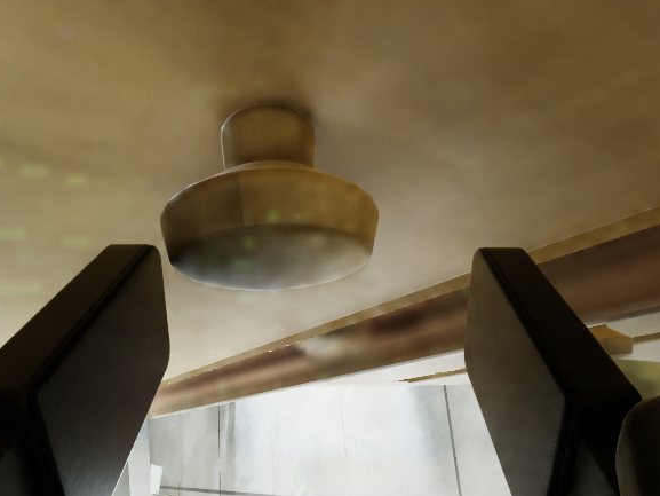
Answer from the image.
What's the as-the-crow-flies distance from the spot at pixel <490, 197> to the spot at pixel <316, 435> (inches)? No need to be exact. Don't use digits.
Fifty inches.

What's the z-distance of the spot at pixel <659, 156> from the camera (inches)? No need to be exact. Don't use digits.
Four inches.

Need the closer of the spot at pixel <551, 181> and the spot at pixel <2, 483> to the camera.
The spot at pixel <2, 483>.

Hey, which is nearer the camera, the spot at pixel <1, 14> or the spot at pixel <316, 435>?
The spot at pixel <1, 14>.

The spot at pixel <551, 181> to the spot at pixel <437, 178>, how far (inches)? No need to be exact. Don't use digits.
One inch.

